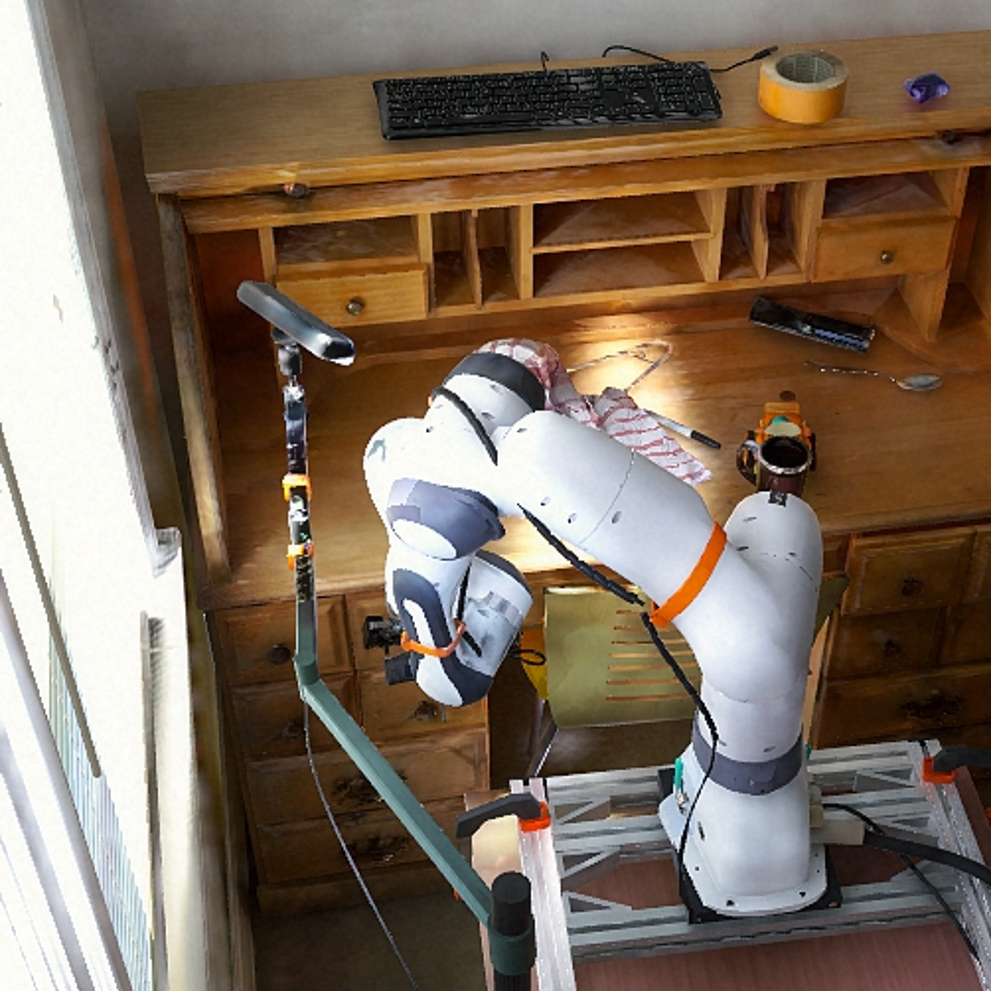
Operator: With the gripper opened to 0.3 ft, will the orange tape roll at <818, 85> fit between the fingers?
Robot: no
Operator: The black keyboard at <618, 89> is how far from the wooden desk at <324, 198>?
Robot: 1.4 ft
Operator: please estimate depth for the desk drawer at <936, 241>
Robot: 8.2 ft
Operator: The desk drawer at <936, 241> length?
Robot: 0.7 ft
